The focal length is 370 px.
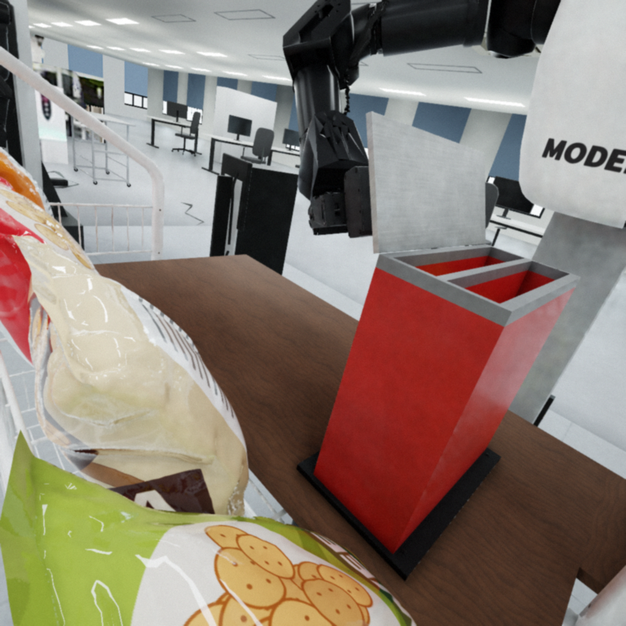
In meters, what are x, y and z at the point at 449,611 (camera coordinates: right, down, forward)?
(0.083, 0.181, 0.225)

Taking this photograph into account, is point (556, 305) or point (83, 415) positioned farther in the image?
point (556, 305)

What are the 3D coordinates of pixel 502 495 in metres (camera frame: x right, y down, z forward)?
(0.163, 0.156, 0.317)

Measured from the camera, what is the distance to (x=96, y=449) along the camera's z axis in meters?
0.166

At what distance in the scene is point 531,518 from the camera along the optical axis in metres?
0.302

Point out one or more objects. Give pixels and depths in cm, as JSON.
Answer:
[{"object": "tall red box", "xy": [474, 345], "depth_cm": 18.2}, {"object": "snack rack", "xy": [126, 147], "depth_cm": 53.7}, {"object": "beige snack bag", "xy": [95, 334], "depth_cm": 14.2}]

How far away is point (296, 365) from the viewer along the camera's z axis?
16.84 inches

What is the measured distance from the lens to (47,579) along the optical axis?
8.7 centimetres

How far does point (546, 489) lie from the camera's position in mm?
334

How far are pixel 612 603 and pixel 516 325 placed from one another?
0.626 ft

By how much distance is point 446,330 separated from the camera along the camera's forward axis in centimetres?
19.1

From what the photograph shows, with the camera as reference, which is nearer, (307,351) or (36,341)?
(36,341)

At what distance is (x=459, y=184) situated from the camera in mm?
282

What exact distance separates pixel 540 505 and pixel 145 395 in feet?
1.114

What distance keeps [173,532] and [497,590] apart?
239 millimetres

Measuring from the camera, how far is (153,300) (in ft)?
1.623

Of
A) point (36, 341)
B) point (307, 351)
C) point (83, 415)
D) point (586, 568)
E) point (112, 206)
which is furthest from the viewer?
point (112, 206)

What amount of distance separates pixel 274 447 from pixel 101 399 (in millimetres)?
207
